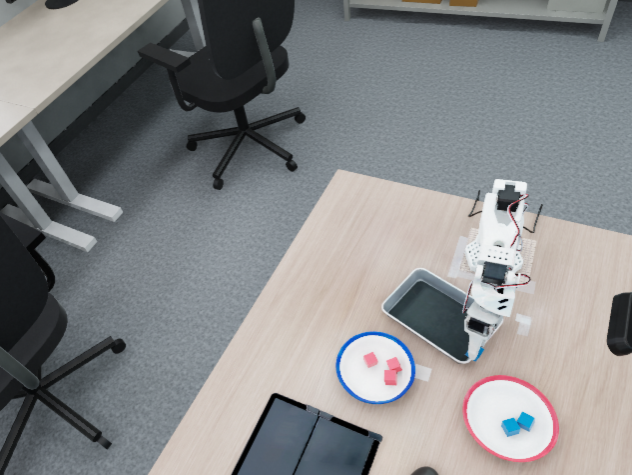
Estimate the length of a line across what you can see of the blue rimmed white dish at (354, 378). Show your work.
Physical size ≈ 14.3 cm
Opposite edges: (335, 367), (415, 367)
Apparent size = 415 − 335 = 80 px
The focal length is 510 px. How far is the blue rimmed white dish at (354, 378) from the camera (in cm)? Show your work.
Distance from the camera = focal length × physical size / apparent size = 510 × 14.3 / 80 = 91.2 cm
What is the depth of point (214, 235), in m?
2.291
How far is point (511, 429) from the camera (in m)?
0.831
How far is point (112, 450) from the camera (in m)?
1.742
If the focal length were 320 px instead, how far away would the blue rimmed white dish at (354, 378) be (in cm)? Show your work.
Distance from the camera = focal length × physical size / apparent size = 320 × 14.3 / 80 = 57.2 cm
